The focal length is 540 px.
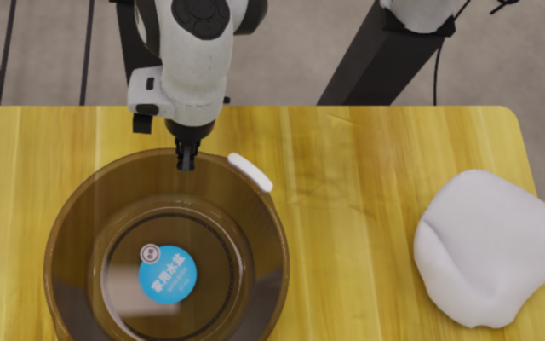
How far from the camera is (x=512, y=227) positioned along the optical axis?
3.350 ft

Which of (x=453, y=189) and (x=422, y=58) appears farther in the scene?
(x=422, y=58)

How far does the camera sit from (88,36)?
1724 mm

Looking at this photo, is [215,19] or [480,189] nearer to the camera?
[215,19]

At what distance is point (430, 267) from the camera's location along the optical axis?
0.987 meters

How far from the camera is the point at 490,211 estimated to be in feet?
3.353

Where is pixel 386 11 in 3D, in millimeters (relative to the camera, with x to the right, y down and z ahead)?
(260, -364, 1231)

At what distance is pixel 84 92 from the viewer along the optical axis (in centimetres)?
165.7

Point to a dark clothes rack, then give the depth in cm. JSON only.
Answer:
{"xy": [90, 11], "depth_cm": 175.4}

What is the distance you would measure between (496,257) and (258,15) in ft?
2.149

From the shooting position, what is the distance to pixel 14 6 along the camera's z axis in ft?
5.618

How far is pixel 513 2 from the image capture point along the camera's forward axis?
231.5 centimetres

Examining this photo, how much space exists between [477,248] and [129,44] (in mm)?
890

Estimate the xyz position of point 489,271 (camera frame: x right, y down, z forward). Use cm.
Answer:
(41.4, 19.3, 102.8)

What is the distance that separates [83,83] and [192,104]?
1.090 metres

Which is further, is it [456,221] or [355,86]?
[355,86]

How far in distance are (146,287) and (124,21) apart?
0.596 meters

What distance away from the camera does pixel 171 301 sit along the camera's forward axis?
94.8 cm
